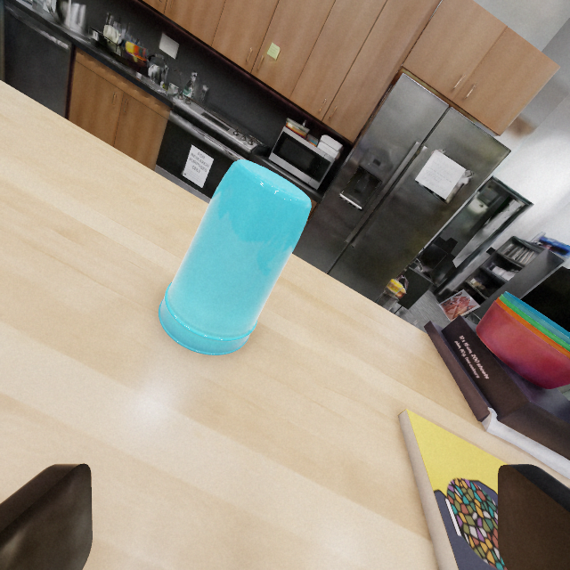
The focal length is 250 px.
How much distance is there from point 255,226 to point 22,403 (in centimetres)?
13.0

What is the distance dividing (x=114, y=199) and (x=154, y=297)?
154mm

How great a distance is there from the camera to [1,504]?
4.1 centimetres

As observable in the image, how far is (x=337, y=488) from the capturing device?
149mm

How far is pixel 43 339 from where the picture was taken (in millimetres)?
132

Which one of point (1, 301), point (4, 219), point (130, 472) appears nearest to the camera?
point (130, 472)

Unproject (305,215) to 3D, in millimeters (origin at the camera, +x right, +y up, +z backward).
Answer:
(12, 41, -147)

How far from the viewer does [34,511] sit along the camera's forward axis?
0.136ft

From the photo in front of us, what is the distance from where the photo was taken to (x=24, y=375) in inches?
4.61

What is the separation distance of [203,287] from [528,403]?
33.9cm

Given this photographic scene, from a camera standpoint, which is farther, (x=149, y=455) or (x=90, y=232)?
(x=90, y=232)

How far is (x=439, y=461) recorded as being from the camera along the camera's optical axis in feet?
0.624

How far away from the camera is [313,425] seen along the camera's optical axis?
0.573 ft

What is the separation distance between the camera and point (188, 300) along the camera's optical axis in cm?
16.0

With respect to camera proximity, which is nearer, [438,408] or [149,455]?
[149,455]

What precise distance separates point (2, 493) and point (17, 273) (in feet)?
0.396

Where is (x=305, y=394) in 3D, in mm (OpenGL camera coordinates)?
(16, -84, -192)
